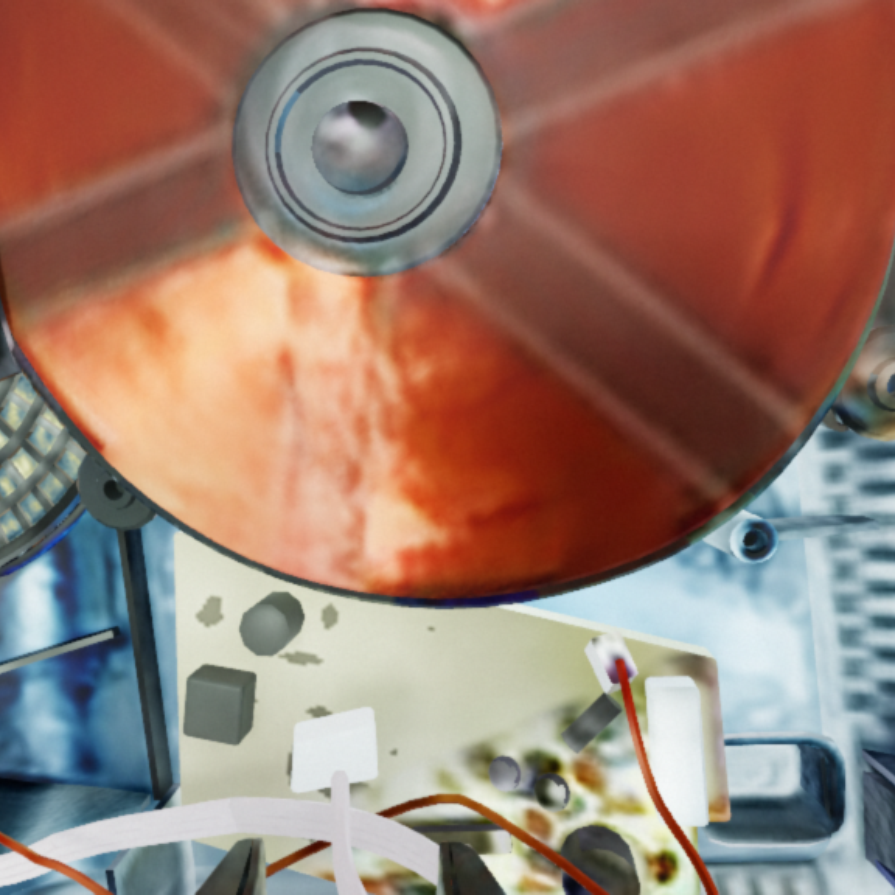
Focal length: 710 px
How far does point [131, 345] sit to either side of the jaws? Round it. left by 4 centimeters
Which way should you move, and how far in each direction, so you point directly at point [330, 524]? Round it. left by 0 centimeters, up by 3 centimeters
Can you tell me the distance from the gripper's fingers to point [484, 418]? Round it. 7 centimeters
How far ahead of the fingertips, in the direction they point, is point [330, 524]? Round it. 4 centimeters
